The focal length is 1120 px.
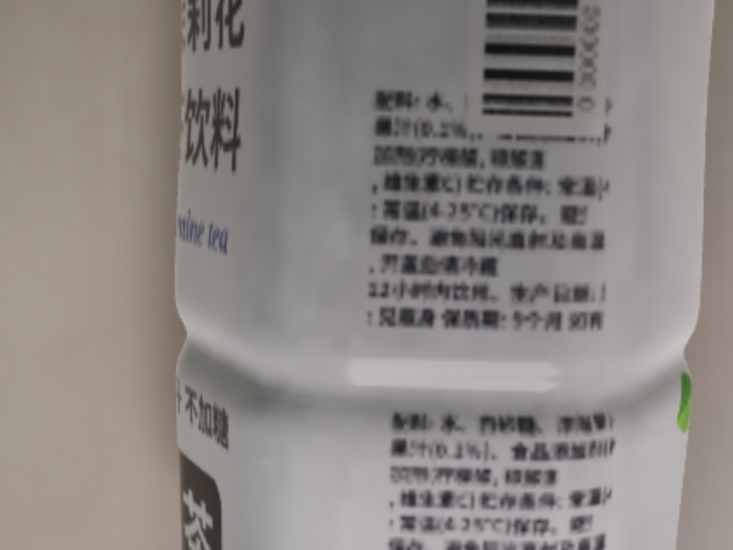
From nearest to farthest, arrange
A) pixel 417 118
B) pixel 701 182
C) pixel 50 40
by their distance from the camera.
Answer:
pixel 417 118 → pixel 701 182 → pixel 50 40

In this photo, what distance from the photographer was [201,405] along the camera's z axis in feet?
0.427

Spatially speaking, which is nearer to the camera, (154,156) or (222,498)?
(222,498)

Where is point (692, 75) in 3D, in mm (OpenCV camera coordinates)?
(37, -22, 125)

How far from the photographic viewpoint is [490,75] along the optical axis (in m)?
0.108

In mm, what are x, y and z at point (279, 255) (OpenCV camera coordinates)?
(-9, -2, 113)

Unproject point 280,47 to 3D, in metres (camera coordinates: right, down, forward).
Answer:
(-0.008, -0.022, 0.111)

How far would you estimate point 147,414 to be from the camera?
0.177 metres

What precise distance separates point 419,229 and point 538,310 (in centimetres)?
1.4

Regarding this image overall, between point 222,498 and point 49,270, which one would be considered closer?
point 222,498

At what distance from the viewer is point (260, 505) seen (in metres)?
0.119

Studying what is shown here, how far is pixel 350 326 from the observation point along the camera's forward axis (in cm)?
11.1

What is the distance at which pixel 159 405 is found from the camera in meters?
0.177

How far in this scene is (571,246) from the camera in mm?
110

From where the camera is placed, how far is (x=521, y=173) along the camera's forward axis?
0.359 feet

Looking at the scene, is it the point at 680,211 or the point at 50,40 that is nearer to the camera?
the point at 680,211

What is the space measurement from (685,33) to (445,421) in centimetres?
5.0

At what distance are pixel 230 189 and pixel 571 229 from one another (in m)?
0.036

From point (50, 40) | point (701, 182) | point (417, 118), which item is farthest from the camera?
point (50, 40)

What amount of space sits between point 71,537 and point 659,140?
4.54 inches

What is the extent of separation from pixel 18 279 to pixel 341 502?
0.082m

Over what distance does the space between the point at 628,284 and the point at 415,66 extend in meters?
0.031

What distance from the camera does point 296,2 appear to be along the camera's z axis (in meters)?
0.110
